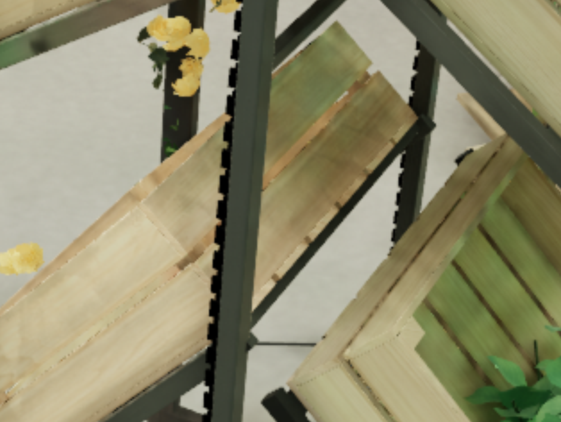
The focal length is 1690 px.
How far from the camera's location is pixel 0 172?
2816 millimetres

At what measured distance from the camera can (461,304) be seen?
173.2cm

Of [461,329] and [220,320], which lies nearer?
[220,320]

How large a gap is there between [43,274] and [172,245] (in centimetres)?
41.2

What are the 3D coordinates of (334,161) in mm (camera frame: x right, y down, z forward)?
(56, -50, 1729)

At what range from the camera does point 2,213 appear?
271.3cm

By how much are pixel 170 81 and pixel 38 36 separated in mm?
556

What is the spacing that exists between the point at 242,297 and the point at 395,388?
155 millimetres

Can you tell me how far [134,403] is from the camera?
160.9cm

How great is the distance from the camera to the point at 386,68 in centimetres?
325.1

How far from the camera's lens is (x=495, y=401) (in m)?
1.661

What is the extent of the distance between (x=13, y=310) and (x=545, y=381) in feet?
1.746

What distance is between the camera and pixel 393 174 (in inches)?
114.82

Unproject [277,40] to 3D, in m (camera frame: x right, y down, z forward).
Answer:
(-0.002, -0.143, 1.423)

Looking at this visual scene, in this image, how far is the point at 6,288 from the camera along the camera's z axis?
2542mm

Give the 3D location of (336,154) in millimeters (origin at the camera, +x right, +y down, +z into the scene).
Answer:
(58, -58, 1737)

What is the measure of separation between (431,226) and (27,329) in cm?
40.6

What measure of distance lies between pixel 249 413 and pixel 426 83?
2.194 ft

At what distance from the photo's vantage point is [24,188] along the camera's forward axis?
2.780m
